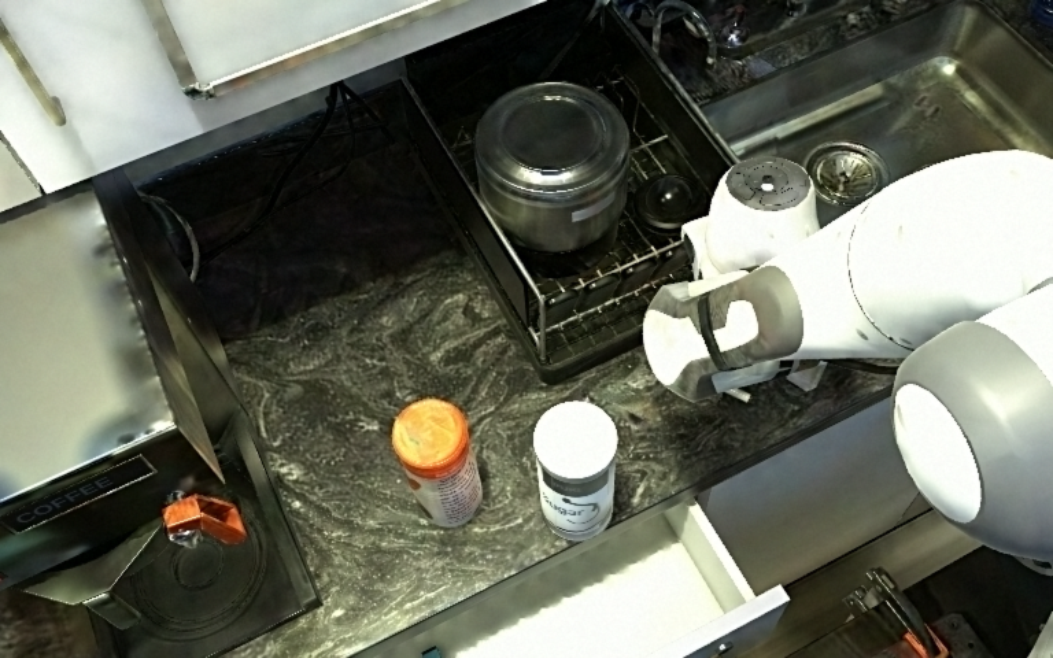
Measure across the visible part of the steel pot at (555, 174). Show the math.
True size ≈ 21.9 cm
Opposite edges: (551, 81), (551, 278)
Apparent size = 278 - 81 = 197 px
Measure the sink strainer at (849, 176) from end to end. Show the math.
True size ≈ 8.3 cm
Opposite edges: (819, 176), (877, 176)
Apparent size = 877 - 819 = 58 px
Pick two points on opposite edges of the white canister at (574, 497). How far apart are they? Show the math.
True size ≈ 7.3 cm
Opposite edges: (540, 499), (612, 496)
Apparent size = sqrt((612 - 540)^2 + (499 - 496)^2) = 72 px
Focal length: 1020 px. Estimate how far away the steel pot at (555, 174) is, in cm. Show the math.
Distance from the camera = focal length * true size / apparent size = 1020 * 21.9 / 197 = 113.4 cm
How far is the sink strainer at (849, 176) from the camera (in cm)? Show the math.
Distance from the camera = focal length * true size / apparent size = 1020 * 8.3 / 58 = 146.0 cm
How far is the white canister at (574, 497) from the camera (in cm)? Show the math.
Distance from the camera = focal length * true size / apparent size = 1020 * 7.3 / 72 = 103.4 cm
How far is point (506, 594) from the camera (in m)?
1.244
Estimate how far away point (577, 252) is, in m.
1.134
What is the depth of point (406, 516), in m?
1.107
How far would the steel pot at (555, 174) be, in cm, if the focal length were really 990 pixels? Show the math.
Distance from the camera = focal length * true size / apparent size = 990 * 21.9 / 197 = 110.1 cm
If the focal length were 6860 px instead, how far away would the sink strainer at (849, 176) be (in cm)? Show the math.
Distance from the camera = focal length * true size / apparent size = 6860 * 8.3 / 58 = 981.7 cm
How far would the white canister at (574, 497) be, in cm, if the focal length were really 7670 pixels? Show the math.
Distance from the camera = focal length * true size / apparent size = 7670 * 7.3 / 72 = 777.7 cm
